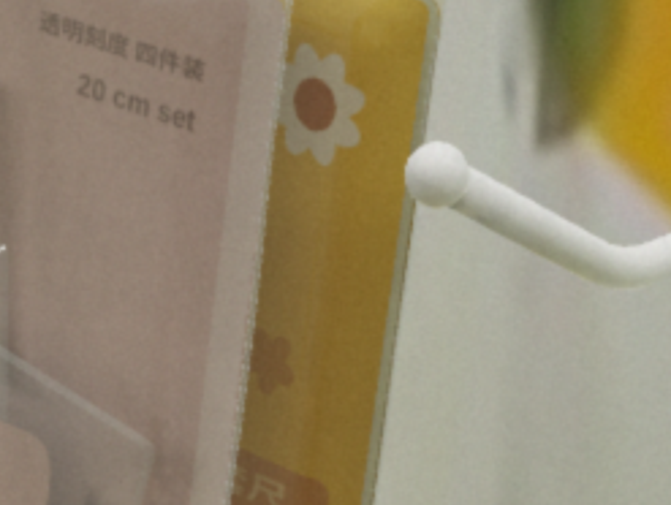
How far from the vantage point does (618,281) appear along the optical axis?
0.252m

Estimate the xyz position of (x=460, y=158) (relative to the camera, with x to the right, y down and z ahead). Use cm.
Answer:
(0.9, -0.6, 23.0)

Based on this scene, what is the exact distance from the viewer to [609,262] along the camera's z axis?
250 mm

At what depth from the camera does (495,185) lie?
235mm

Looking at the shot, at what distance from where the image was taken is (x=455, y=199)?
0.755ft

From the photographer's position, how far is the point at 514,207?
237 millimetres

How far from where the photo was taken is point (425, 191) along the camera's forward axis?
0.752 feet

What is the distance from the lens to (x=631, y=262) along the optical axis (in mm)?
252

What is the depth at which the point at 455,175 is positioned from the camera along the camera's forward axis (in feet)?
0.752

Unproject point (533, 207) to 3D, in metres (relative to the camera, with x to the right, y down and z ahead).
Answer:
(0.014, -0.003, 0.240)

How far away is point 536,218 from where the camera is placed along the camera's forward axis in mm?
240

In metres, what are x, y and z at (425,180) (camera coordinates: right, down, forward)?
(0.006, -0.005, 0.229)
